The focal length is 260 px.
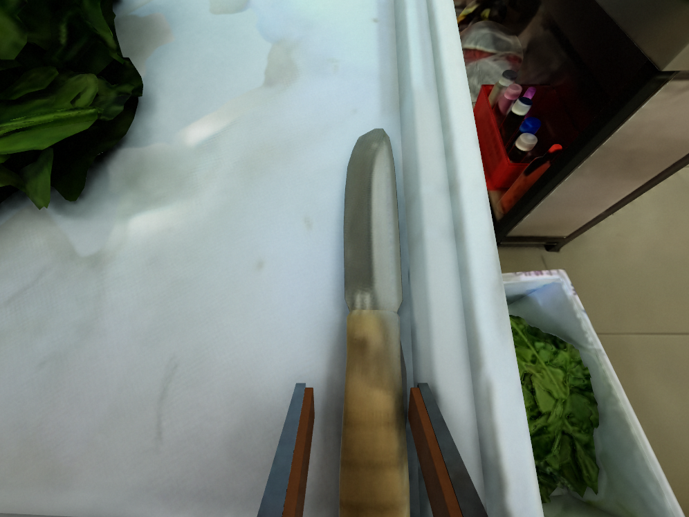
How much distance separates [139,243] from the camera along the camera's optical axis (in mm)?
150

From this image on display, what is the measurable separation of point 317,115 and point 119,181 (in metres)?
0.132

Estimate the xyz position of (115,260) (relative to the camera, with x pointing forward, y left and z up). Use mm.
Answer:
(147, 127, -1)

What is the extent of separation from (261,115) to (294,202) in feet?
0.242

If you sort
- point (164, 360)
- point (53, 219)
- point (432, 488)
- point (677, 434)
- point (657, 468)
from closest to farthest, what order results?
point (432, 488)
point (164, 360)
point (53, 219)
point (657, 468)
point (677, 434)

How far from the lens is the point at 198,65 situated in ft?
0.651

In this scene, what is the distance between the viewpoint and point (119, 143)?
0.174m

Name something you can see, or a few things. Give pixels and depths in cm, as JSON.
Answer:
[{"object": "small bottle", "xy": [529, 139], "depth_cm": 88.8}, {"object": "knife", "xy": [371, 261], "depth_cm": 13.6}]

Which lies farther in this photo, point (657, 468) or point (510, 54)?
point (510, 54)

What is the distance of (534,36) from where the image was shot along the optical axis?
120.2 cm

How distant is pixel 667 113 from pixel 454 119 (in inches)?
30.65

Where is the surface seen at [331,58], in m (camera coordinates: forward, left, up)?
(0.198, 0.009, 0.152)

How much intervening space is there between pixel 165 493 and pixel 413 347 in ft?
0.402

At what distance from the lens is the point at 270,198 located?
0.158m

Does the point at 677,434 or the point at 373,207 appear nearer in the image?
the point at 373,207

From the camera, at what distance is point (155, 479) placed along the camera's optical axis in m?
0.113

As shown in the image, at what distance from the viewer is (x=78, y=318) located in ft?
0.448

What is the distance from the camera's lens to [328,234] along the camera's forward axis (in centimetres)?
14.9
